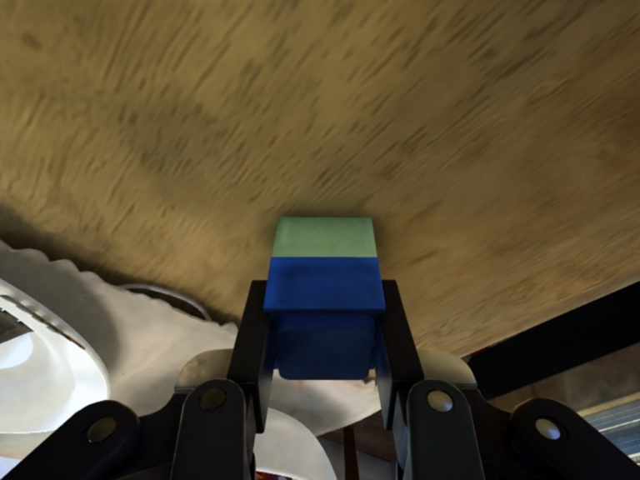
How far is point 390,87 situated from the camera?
0.10 m

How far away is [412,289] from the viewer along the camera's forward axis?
15.0 cm

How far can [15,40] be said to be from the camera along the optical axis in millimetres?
89

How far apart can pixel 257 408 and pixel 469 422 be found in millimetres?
45

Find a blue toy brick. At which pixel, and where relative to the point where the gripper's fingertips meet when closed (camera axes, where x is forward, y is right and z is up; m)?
(307, 342), offset (-0.019, -0.004, -0.007)

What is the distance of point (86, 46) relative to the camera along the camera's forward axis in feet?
0.29

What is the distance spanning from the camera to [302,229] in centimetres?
11.9

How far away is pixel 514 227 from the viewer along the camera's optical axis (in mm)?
127

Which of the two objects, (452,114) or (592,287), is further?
(592,287)

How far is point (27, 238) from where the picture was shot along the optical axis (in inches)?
5.23

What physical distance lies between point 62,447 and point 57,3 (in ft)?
0.31

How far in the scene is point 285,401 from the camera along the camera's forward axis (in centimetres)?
21.3

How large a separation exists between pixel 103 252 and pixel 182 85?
7.6 centimetres

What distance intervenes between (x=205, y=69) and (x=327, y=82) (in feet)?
0.10

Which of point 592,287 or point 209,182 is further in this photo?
point 592,287

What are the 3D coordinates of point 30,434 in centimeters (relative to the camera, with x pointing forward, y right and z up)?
(24.4, -19.3, -13.0)

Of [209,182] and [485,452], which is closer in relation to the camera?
[485,452]

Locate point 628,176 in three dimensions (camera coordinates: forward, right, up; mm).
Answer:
(112, 95, 20)
